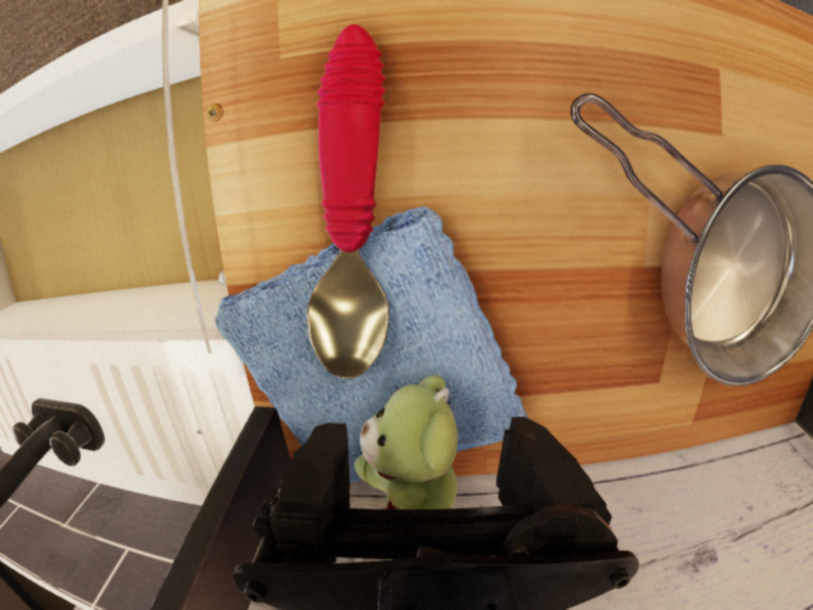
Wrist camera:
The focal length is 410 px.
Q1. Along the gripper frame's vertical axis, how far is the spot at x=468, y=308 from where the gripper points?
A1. Move the gripper 1.9 inches up.

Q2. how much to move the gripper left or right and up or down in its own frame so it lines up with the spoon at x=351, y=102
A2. It's 1.0 inches left and 4.7 inches up.

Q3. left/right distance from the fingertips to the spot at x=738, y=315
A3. Close to 6.2 inches right.

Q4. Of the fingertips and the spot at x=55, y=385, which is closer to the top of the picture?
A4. The spot at x=55, y=385 is nearer the top of the picture than the fingertips.

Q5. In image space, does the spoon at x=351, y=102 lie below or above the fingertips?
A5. In the photo, the spoon at x=351, y=102 is above the fingertips.

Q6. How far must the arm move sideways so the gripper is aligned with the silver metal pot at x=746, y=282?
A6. Probably 6.2 inches right.

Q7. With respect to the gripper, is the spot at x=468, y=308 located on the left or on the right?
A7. Confirmed: right.

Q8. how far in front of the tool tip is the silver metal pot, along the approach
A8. I'd say 1.0 inches.

